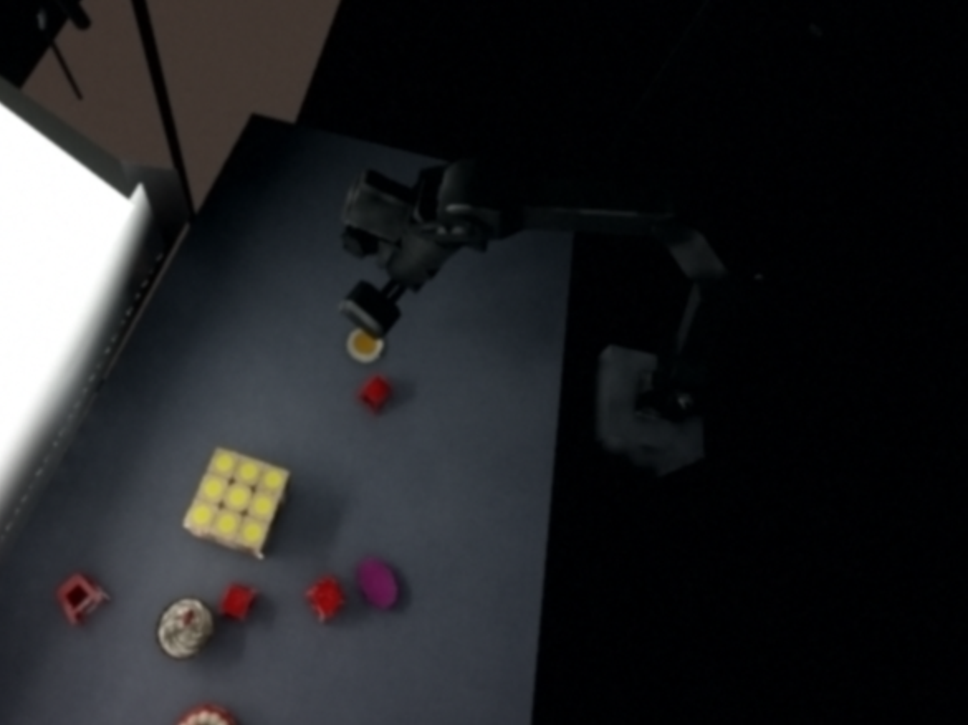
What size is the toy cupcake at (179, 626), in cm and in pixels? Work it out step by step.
Real size ≈ 5.6 cm
Endpoints: (159, 621), (211, 634)
Size in the image = √((211 - 159)² + (634 - 621)²) = 54 px
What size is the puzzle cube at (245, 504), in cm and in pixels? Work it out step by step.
Real size ≈ 9.0 cm
Endpoints: (200, 487), (277, 516)
Size in the image = √((277 - 200)² + (516 - 487)²) = 82 px
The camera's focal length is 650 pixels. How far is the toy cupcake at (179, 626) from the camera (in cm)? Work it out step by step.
Distance from the camera = focal length × real size / size in the image = 650 × 5.6 / 54 = 67.4 cm
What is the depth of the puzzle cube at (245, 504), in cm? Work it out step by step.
Distance from the camera = focal length × real size / size in the image = 650 × 9.0 / 82 = 71.3 cm
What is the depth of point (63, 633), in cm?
70.2
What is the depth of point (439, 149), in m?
2.076
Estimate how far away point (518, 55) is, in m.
2.306
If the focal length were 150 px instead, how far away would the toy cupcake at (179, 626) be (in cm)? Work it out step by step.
Distance from the camera = focal length × real size / size in the image = 150 × 5.6 / 54 = 15.6 cm
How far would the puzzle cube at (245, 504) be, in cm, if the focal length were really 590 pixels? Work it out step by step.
Distance from the camera = focal length × real size / size in the image = 590 × 9.0 / 82 = 64.8 cm
